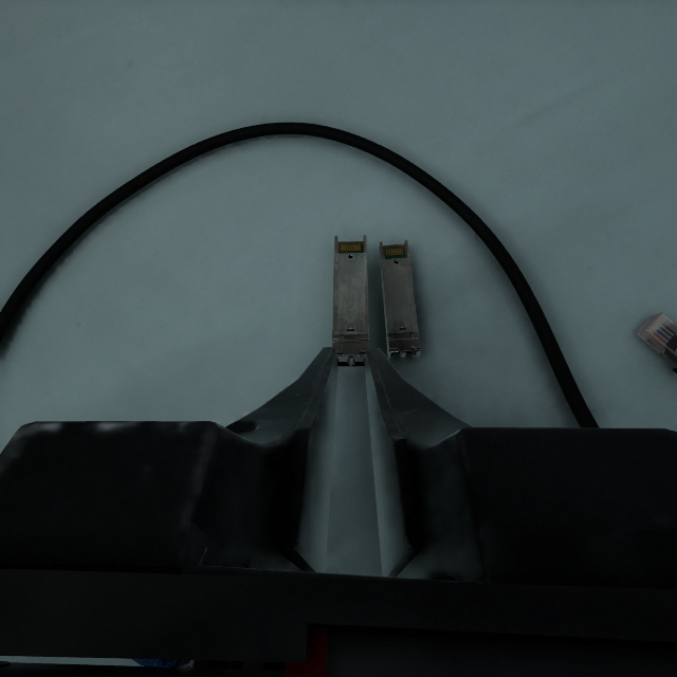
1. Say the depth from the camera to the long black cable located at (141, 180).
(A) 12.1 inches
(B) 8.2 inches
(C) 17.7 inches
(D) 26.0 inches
(B) 8.2 inches
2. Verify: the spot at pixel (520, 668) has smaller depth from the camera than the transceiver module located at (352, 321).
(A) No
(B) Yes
(B) Yes
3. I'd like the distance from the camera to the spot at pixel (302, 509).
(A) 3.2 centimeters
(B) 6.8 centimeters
(B) 6.8 centimeters
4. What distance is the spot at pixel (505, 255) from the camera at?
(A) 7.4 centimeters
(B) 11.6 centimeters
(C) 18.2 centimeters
(C) 18.2 centimeters
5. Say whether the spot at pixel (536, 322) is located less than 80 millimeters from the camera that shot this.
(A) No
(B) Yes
(A) No
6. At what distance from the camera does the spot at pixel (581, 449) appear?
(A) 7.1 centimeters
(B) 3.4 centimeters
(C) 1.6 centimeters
(B) 3.4 centimeters
